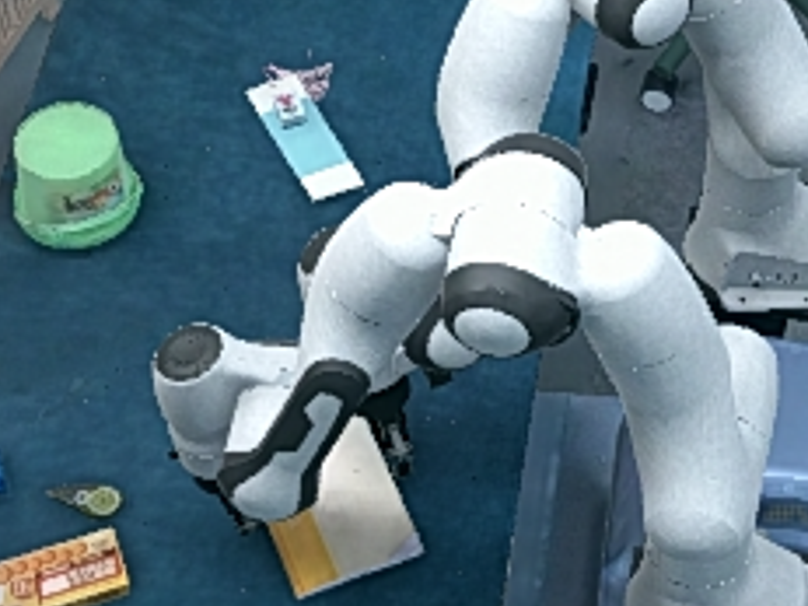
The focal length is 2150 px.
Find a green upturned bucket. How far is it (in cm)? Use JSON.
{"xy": [57, 201], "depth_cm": 256.4}
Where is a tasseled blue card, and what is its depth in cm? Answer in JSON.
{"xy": [337, 173], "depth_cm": 271.3}
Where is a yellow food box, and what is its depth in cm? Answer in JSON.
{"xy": [26, 586], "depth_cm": 231.9}
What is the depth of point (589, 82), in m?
2.887
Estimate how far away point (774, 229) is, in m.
2.549
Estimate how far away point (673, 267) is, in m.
1.901
